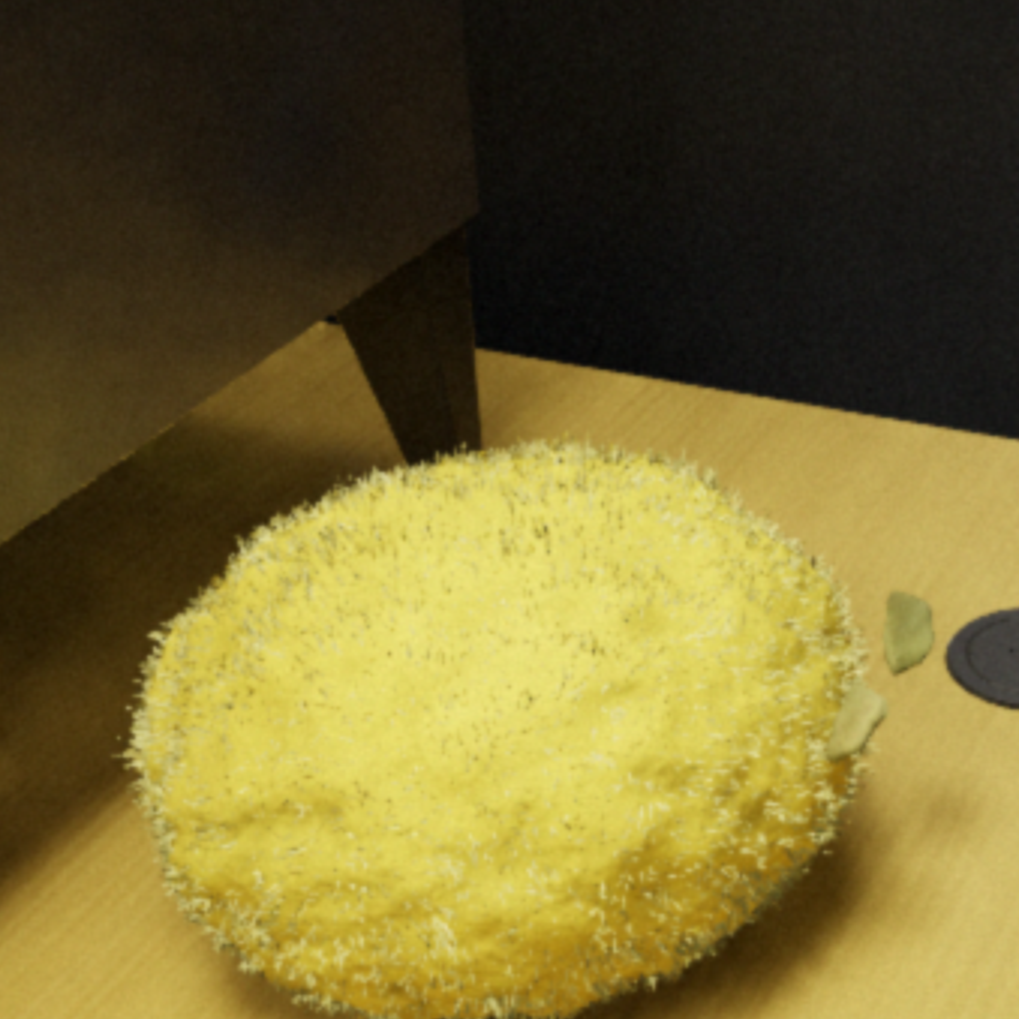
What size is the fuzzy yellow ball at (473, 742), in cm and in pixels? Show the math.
Physical size ≈ 16.6 cm
Opposite edges: (154, 859), (847, 607)
Size in pixels = √((847 - 154)² + (859 - 607)²) = 737 px
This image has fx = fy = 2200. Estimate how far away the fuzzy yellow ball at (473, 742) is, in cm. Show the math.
Distance from the camera = focal length × physical size / size in pixels = 2200 × 16.6 / 737 = 49.6 cm
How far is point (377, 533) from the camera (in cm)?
48.4
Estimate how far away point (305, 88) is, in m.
0.57
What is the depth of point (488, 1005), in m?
0.47
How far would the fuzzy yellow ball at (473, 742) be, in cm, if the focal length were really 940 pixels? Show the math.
Distance from the camera = focal length × physical size / size in pixels = 940 × 16.6 / 737 = 21.2 cm
